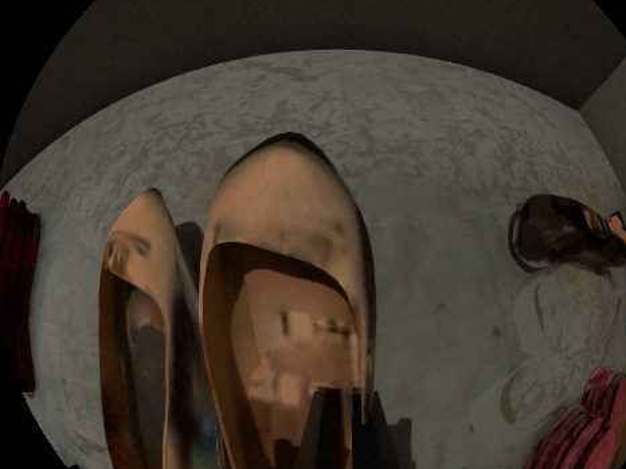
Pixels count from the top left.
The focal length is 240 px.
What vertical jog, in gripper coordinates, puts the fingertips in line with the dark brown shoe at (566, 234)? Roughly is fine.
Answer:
8 centimeters up
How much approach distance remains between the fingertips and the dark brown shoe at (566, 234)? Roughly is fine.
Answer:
8 centimeters
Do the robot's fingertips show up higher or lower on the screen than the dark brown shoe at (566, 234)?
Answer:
lower
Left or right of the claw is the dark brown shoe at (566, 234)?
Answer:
right
